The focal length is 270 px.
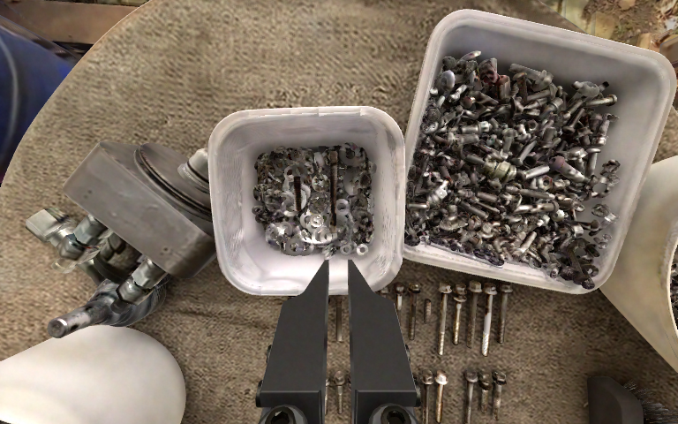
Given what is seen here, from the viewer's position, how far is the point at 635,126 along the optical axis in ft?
0.545

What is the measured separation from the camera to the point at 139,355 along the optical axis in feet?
0.631

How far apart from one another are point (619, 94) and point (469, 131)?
0.103m

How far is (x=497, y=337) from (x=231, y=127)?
25.0 cm

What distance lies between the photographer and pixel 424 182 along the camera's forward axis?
176 millimetres

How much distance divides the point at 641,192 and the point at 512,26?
12.6 cm

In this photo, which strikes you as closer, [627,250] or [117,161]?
[117,161]

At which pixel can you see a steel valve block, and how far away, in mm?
(154, 243), 141 mm

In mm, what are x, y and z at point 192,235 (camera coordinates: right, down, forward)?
(-77, 12, 142)

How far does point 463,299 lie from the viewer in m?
0.209

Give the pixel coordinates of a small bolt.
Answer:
(527, 175)

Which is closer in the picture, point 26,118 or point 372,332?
point 372,332

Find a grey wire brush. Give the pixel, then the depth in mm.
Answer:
(602,393), 208 mm

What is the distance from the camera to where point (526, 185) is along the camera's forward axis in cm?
18.4

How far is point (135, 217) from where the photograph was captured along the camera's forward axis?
138 mm

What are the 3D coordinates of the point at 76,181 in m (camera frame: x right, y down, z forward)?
(-0.131, -0.015, 0.134)

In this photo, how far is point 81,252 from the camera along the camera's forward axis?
0.148 metres

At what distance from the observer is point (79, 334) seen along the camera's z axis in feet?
0.637

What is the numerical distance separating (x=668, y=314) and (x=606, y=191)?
0.244 ft

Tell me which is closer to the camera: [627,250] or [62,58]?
[627,250]
